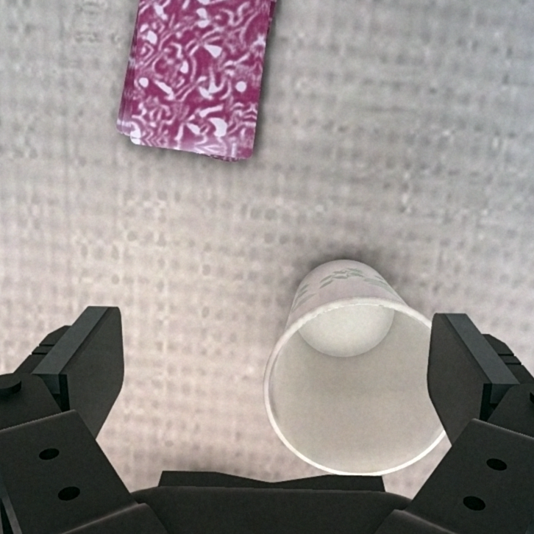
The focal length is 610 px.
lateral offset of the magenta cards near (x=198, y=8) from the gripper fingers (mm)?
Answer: 35 millimetres left, approximately.
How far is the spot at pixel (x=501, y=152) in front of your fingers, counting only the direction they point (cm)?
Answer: I'd say 15.1 centimetres.
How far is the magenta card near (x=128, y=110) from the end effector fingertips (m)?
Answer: Around 0.170 metres, I'd say.
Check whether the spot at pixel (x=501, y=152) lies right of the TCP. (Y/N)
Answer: Y.
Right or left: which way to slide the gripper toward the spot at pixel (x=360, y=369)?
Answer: That's right.
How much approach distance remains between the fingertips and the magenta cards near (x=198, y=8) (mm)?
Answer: Still 146 millimetres.
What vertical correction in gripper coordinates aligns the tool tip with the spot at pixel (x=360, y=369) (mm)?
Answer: You'd move 74 millimetres down.
